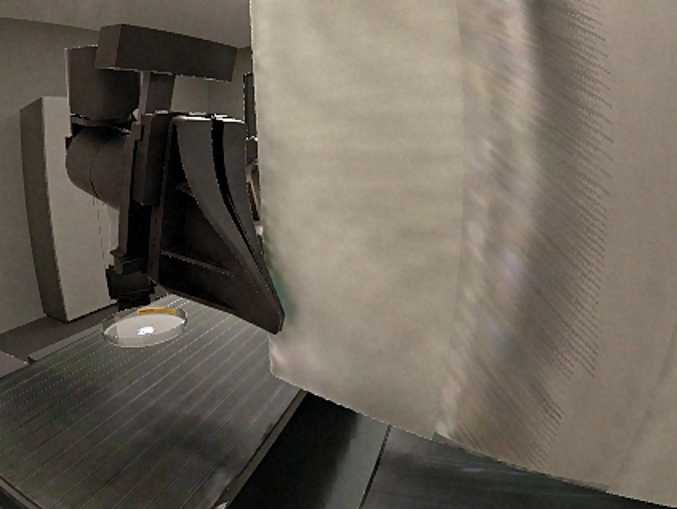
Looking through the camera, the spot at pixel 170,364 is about 0.30 m away.
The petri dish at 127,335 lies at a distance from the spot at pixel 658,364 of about 0.42 m.
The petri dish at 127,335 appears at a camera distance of 0.35 m.
